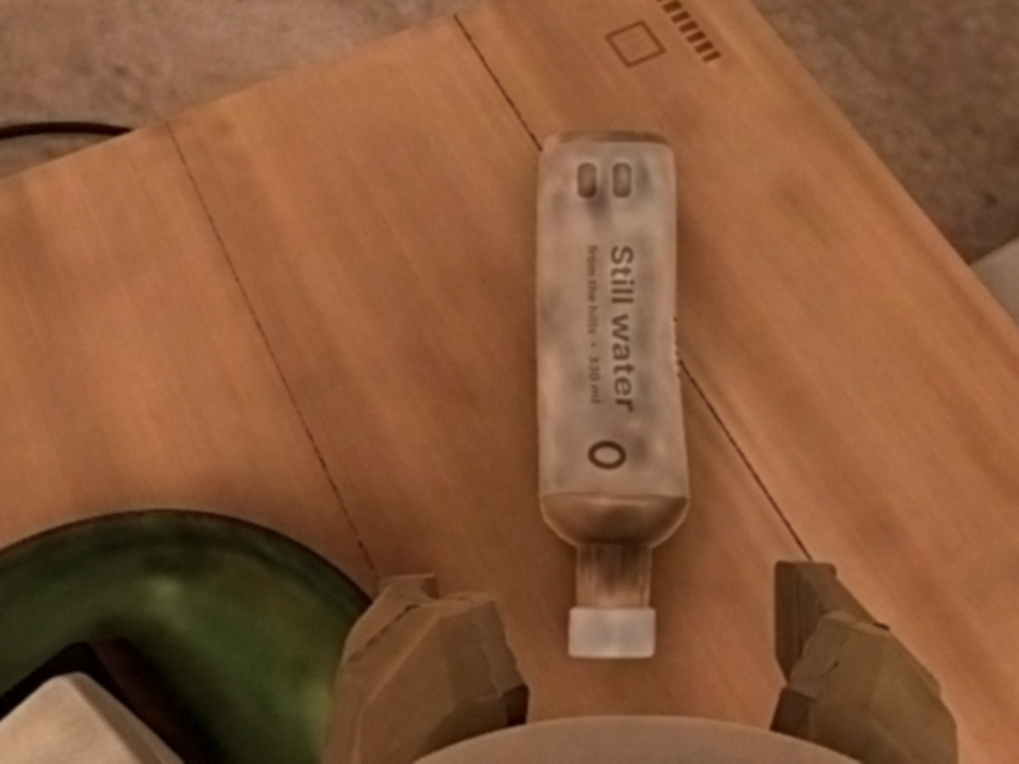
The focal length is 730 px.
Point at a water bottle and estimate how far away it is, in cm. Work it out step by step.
Position in the image: (617, 329)
Edge pixels: (607, 131), (616, 606)
Apparent size = √((616 - 607)² + (606 - 131)²) = 475 px
Actual size ≈ 18.6 cm
Distance from the camera = focal length × actual size / apparent size = 730 × 18.6 / 475 = 28.6 cm
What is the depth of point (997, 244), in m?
0.885
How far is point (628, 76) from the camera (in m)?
0.385
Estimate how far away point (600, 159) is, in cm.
30.3
